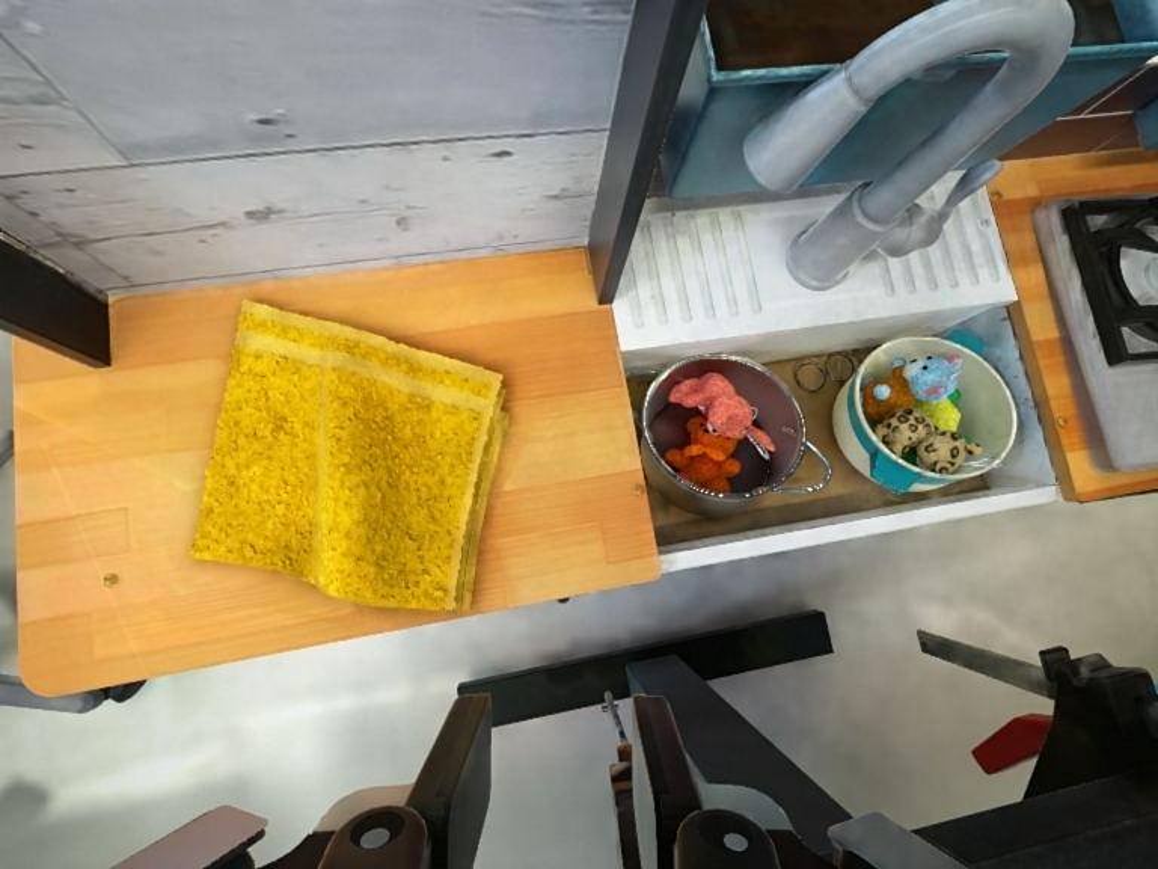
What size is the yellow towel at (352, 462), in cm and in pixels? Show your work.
True span: about 17.7 cm
Edges: (215, 433), (489, 491)
Apparent span = sqrt((489 - 215)^2 + (491 - 433)^2) = 280 px
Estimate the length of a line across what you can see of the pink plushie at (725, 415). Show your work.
True span: about 3.7 cm
Edges: (711, 434), (741, 397)
Apparent span = sqrt((741 - 711)^2 + (434 - 397)^2) = 48 px
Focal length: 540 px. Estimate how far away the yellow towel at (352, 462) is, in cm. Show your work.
Distance from the camera = focal length * true span / apparent span = 540 * 17.7 / 280 = 34.1 cm
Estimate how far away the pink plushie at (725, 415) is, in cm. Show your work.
Distance from the camera = focal length * true span / apparent span = 540 * 3.7 / 48 = 41.6 cm
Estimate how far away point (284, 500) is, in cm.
34.2
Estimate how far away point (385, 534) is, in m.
0.332
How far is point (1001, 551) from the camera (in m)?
1.003
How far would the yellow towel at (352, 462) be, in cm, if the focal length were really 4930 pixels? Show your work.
Distance from the camera = focal length * true span / apparent span = 4930 * 17.7 / 280 = 311.6 cm
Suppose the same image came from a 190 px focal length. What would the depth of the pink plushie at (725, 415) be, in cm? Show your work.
Distance from the camera = focal length * true span / apparent span = 190 * 3.7 / 48 = 14.6 cm
